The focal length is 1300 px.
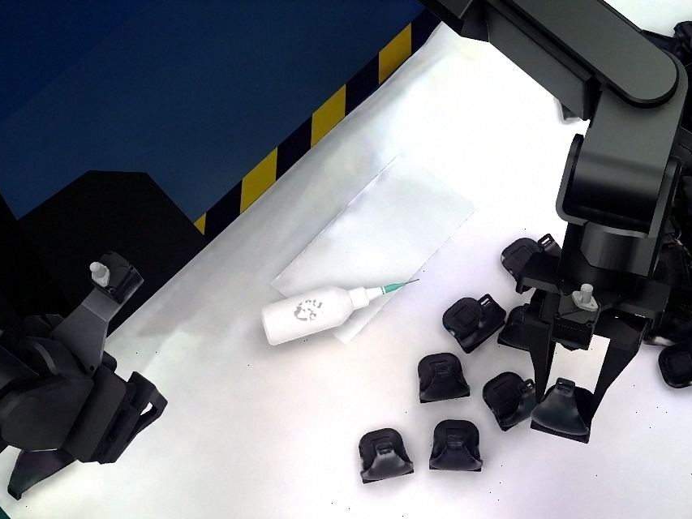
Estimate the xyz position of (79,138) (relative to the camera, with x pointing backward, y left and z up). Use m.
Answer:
(-2.245, 0.463, 0.210)

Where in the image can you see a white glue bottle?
(317,302)

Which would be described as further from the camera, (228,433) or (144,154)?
(144,154)

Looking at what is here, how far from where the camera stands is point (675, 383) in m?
1.074

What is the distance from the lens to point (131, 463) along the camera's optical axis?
108.4 cm

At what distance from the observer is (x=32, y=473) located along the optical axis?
106.9cm

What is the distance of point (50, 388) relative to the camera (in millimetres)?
843

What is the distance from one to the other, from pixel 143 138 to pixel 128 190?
351 millimetres

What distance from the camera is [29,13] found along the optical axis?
239.2 cm

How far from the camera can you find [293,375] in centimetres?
111.1

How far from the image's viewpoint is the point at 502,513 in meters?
1.038

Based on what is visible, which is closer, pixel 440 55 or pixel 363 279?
pixel 363 279

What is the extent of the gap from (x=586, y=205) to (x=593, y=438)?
0.827 feet

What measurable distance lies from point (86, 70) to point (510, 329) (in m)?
1.441

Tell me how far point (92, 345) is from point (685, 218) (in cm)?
53.3

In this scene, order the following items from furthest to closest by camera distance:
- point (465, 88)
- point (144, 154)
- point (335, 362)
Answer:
point (144, 154) → point (465, 88) → point (335, 362)

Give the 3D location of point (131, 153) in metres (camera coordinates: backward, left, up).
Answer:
(-2.221, 0.367, 0.182)

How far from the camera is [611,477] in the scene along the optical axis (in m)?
1.046
